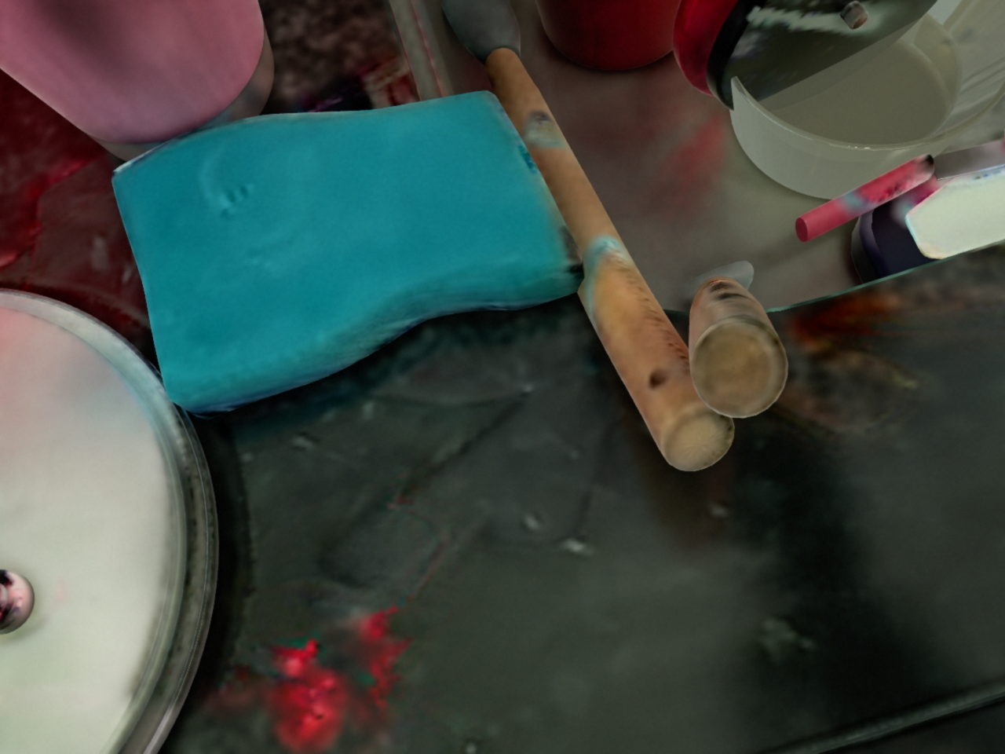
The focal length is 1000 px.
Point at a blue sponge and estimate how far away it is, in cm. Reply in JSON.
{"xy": [295, 225], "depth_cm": 27.1}
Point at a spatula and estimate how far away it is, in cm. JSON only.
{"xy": [743, 365], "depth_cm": 18.0}
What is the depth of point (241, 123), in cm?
28.5
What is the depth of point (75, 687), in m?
0.239
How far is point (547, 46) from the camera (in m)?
0.468
